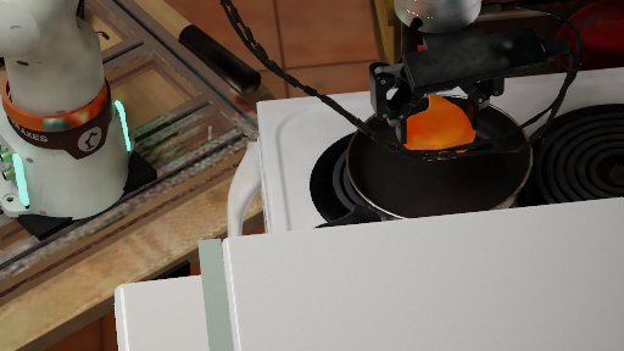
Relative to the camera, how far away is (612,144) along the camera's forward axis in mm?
2341

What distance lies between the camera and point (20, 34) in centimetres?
219.2

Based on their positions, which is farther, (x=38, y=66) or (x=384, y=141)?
(x=38, y=66)

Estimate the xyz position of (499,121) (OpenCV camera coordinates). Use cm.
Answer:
(21.1, -6.1, 233.0)

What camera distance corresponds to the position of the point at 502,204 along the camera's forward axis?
7.276ft

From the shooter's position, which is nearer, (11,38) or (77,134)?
(11,38)

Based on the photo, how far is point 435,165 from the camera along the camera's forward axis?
7.603 ft

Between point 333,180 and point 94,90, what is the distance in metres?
0.30

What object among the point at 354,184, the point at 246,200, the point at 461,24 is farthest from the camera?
the point at 246,200

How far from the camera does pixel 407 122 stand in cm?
223.1

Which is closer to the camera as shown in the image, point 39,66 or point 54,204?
point 39,66

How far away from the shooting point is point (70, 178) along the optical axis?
7.995 ft

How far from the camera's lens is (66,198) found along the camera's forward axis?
2.45 metres

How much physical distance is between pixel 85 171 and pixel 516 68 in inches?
24.08

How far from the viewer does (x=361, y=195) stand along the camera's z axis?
2242mm

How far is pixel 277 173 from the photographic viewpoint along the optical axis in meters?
2.33

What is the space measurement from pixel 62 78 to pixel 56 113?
0.183 ft

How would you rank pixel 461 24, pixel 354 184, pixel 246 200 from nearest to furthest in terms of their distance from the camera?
pixel 461 24
pixel 354 184
pixel 246 200

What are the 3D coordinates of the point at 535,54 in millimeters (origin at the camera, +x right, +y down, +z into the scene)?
(223, -121, 2065)

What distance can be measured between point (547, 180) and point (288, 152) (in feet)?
0.97

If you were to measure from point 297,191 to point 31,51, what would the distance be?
0.34m

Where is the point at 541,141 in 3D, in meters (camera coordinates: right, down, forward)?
(0.262, -0.038, 2.360)

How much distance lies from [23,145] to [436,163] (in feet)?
1.60
